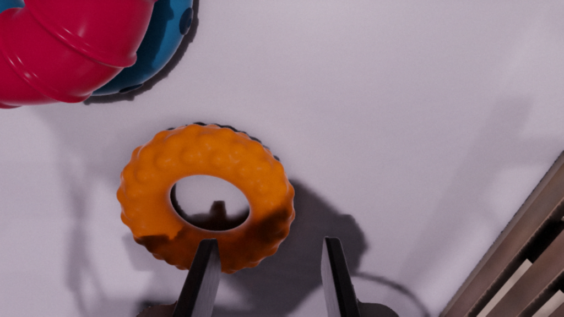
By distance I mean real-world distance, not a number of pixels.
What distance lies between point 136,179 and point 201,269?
52 mm

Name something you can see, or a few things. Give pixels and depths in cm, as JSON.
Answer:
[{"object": "orange ring", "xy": [182, 144], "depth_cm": 11.0}]

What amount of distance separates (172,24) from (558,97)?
0.173 meters

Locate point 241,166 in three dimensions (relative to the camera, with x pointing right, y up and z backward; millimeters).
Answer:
(-17, -3, -112)

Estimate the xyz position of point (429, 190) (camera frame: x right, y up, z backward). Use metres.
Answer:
(0.084, -0.018, -0.147)

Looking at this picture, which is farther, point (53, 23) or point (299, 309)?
point (299, 309)

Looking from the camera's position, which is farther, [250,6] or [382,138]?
[382,138]

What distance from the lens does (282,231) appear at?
131 millimetres

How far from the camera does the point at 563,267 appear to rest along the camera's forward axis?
12.7 cm

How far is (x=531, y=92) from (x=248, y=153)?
135 millimetres

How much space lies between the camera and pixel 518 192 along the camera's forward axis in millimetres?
148

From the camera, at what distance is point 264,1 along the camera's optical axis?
0.344 feet

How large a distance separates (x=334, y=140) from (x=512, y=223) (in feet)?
0.404

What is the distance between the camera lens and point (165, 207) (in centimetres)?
13.2

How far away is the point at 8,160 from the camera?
13.8 centimetres

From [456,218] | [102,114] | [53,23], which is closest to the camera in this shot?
[53,23]

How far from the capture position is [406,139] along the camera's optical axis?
0.133 m

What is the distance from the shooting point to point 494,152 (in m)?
0.136
